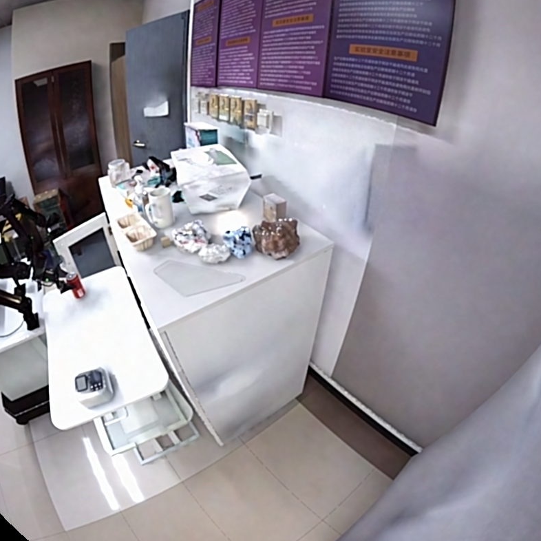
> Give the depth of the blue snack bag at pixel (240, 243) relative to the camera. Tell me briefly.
Maybe 0.765 metres.
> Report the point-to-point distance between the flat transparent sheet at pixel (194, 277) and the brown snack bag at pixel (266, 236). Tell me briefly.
Just about 0.227 metres.
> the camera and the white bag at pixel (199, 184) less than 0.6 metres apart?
Nope.
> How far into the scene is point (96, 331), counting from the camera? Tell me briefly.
0.936 metres or so.
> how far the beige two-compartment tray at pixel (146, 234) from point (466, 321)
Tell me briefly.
Looks like 1.098 metres.
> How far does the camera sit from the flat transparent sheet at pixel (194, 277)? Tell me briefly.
0.728 metres from the camera.
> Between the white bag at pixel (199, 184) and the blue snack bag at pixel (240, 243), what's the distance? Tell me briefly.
I get 0.289 metres.
